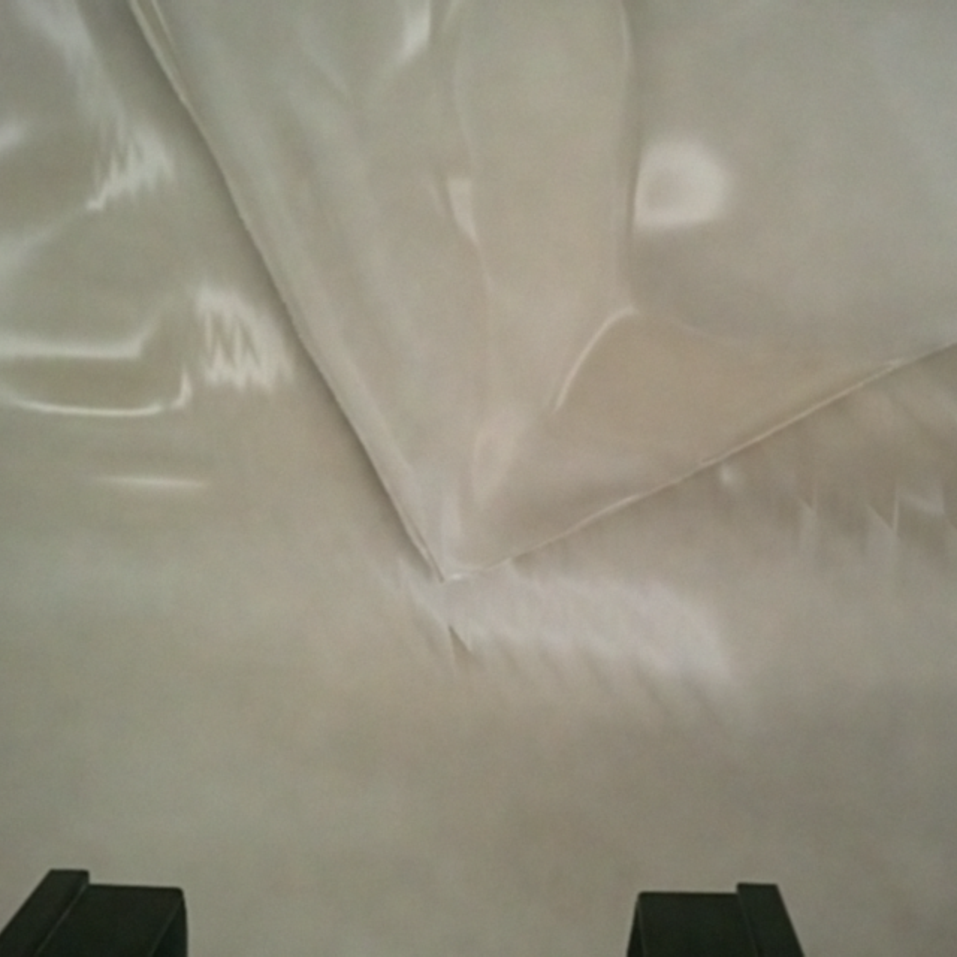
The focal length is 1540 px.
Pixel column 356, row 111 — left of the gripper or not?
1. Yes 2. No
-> 1
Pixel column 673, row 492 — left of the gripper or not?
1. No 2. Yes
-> 1
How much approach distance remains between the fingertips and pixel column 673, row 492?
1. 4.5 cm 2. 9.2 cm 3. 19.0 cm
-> 3
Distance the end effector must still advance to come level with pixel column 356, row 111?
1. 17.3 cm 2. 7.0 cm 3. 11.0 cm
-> 1
